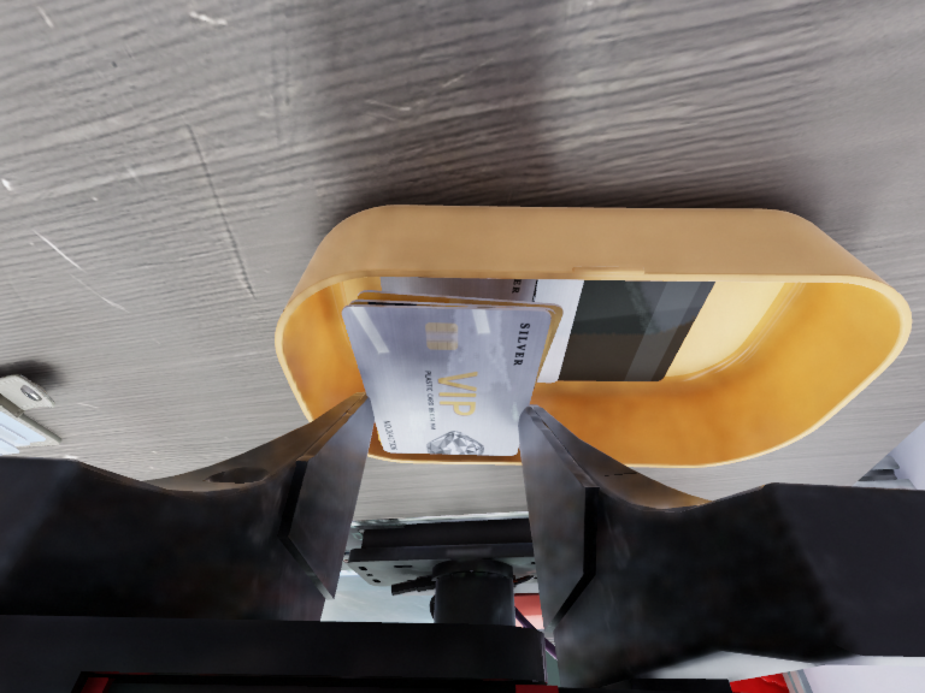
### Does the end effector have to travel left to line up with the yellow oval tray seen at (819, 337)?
nope

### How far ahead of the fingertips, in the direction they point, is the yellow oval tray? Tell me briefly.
Approx. 22 mm.

